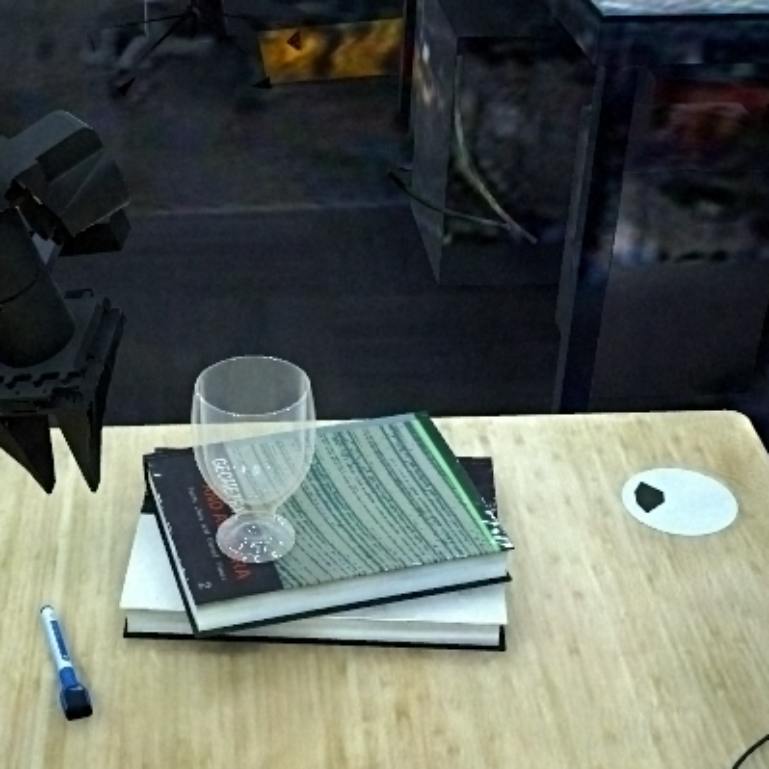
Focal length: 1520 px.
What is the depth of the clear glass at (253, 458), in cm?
109.7
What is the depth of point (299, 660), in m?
1.104
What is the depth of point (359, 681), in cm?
108.5
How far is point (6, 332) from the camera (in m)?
0.963
